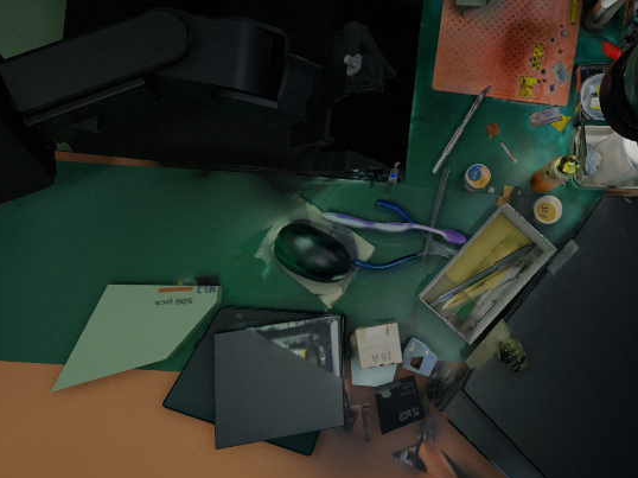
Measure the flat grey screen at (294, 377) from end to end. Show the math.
Physical size ≈ 16.5 cm
Opposite edges: (214, 390), (343, 370)
Size in pixels = sqrt((343 - 214)^2 + (390 - 370)^2) = 131 px
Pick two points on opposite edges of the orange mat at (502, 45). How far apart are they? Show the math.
Physical size ≈ 17.6 cm
Opposite edges: (438, 37), (574, 54)
Size in pixels = sqrt((574 - 438)^2 + (54 - 37)^2) = 137 px
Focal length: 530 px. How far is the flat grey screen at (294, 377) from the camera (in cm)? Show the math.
Distance from the camera = focal length * physical size / size in pixels = 530 * 16.5 / 131 = 66.8 cm
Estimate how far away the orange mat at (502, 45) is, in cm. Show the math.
Distance from the camera = focal length * physical size / size in pixels = 530 * 17.6 / 137 = 68.1 cm
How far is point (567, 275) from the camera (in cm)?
65.1
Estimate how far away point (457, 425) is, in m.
0.672
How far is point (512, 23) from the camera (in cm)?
69.1
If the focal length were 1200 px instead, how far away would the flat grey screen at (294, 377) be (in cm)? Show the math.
Distance from the camera = focal length * physical size / size in pixels = 1200 * 16.5 / 131 = 151.1 cm
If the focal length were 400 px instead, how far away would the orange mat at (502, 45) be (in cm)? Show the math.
Distance from the camera = focal length * physical size / size in pixels = 400 * 17.6 / 137 = 51.4 cm
